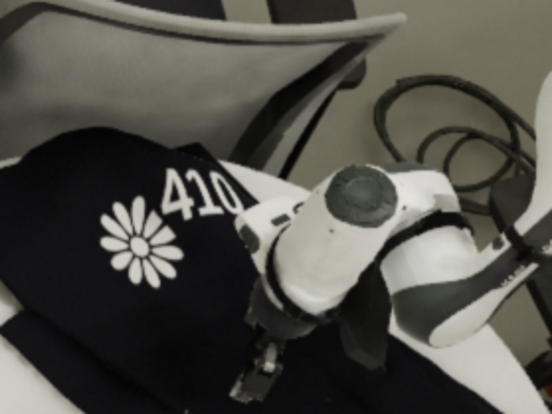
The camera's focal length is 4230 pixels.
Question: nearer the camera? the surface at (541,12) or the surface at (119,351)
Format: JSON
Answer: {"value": "surface at (119,351)"}

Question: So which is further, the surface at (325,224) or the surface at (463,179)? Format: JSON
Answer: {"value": "surface at (463,179)"}

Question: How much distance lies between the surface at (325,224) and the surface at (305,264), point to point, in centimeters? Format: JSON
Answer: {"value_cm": 7}

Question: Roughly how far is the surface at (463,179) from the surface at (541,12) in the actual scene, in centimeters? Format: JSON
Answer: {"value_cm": 31}

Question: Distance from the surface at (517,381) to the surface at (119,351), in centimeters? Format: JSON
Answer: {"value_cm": 45}

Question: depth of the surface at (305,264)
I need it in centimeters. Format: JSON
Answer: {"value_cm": 413}

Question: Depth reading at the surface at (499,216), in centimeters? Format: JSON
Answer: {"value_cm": 462}

